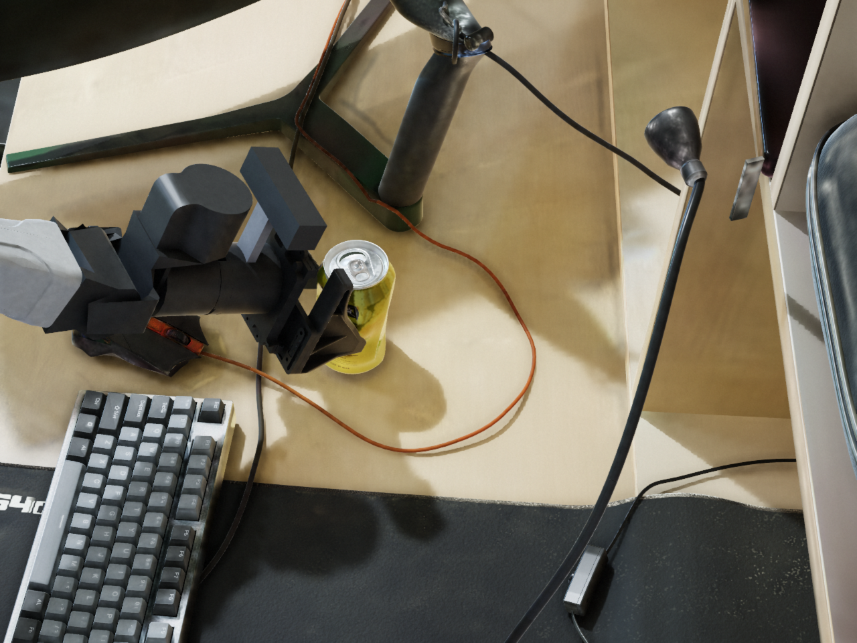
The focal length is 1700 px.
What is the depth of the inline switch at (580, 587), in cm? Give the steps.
Real size ~ 5.7 cm
Opposite edges: (570, 612), (598, 547)
Apparent size = sqrt((598 - 570)**2 + (612 - 547)**2) = 71 px
Depth = focal length * real size / apparent size = 1700 * 5.7 / 71 = 136.5 cm
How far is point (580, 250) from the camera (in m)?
1.577
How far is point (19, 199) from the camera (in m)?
1.586
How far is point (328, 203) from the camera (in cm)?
160.0
